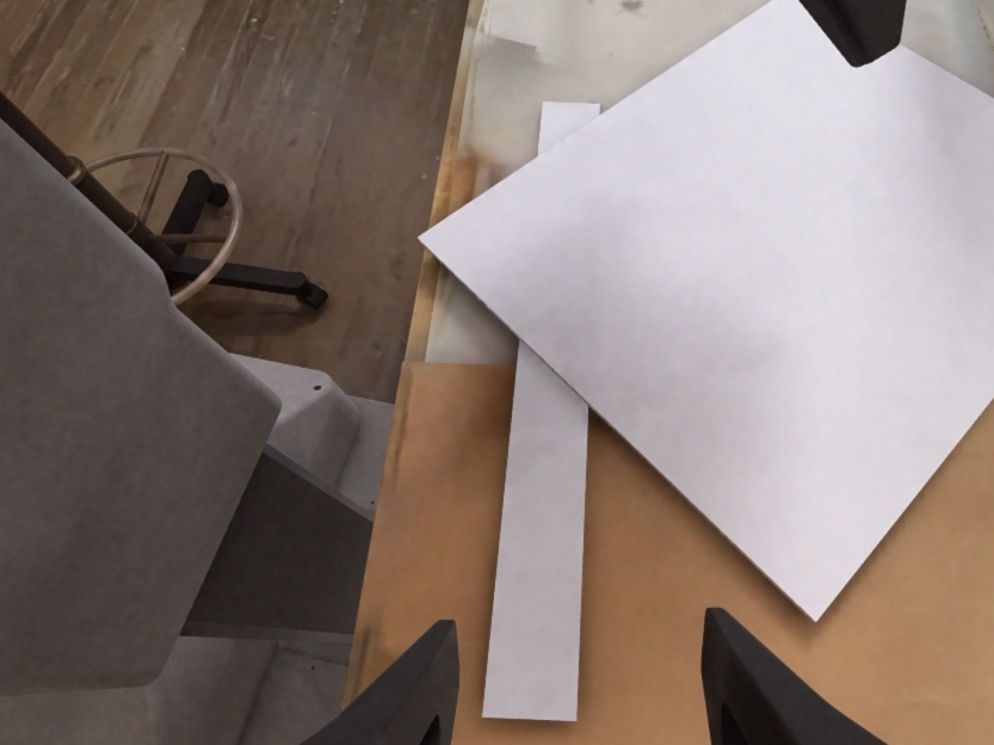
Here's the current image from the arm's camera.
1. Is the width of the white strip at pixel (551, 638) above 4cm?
No.
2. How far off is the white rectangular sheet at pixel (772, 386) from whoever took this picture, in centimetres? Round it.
It's 19cm away.
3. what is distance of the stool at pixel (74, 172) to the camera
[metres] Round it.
Somewhere near 0.92m.
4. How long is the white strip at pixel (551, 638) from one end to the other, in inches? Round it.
4in.
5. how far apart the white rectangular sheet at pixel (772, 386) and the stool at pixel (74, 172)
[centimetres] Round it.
About 116cm apart.
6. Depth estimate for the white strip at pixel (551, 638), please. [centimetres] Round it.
Close to 16cm.
